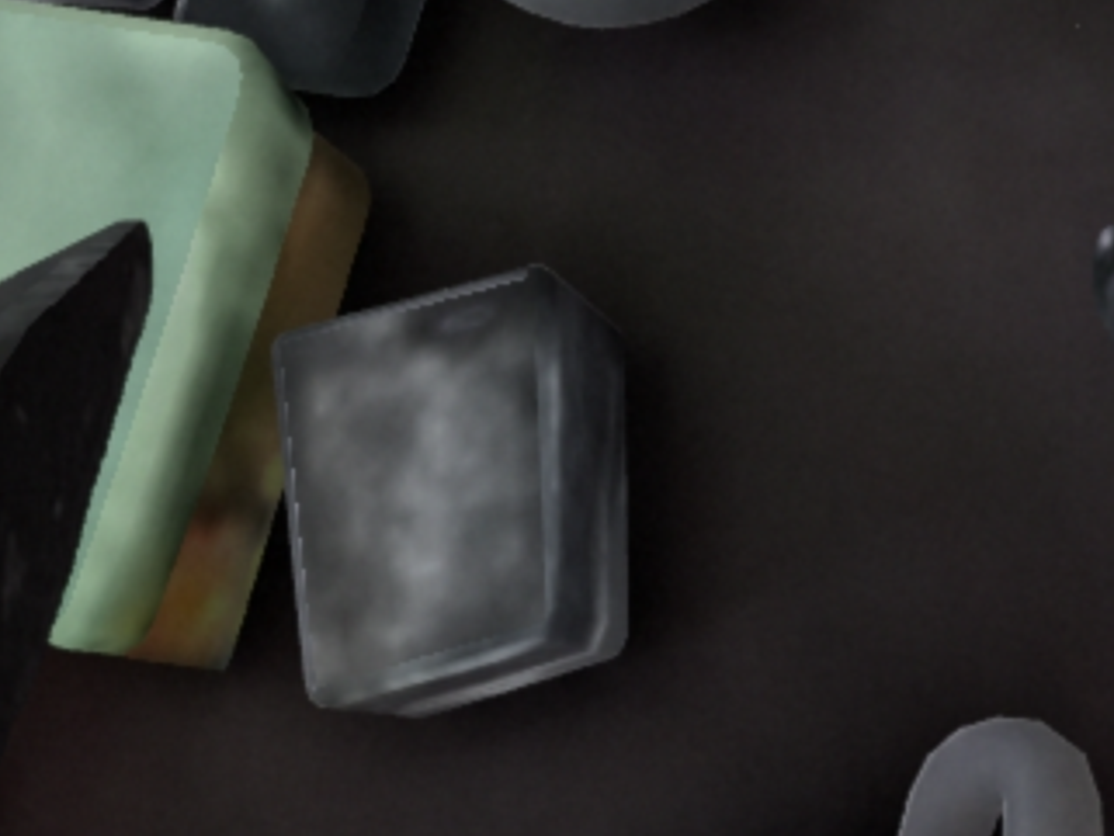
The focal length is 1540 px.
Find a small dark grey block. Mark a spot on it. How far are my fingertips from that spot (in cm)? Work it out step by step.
Where the fingertips would meet: at (617, 229), depth ≈ 13.4 cm
Small dark grey block: at (425, 584), depth ≈ 19.0 cm
Forward = object depth - fingertip depth = 19.0 - 13.4 = 5.6 cm
Right of the fingertips ≈ -1.8 cm
Down from the fingertips ≈ 3.9 cm
Total distance = sqrt(forward^2 + right^2 + down^2) = sqrt(5.6^2 + (-1.8)^2 + 3.9^2) = 7.1 cm
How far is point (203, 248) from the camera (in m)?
0.205
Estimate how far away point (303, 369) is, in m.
0.203
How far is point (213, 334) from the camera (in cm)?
20.9
